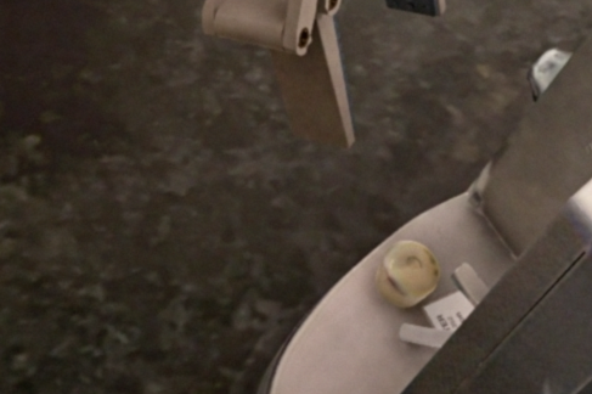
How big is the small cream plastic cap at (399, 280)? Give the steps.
Real span ≈ 2.4 cm
Endpoints: (383, 297), (429, 250)
Apparent span = √((429 - 383)² + (297 - 250)²) = 66 px
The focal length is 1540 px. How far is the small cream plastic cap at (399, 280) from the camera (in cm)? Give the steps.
Distance from the camera = focal length × real span / apparent span = 1540 × 2.4 / 66 = 56.0 cm
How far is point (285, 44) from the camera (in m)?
0.430
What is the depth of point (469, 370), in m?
0.405
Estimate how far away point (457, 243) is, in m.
0.595
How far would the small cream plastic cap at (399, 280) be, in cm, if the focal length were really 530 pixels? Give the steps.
Distance from the camera = focal length × real span / apparent span = 530 × 2.4 / 66 = 19.3 cm
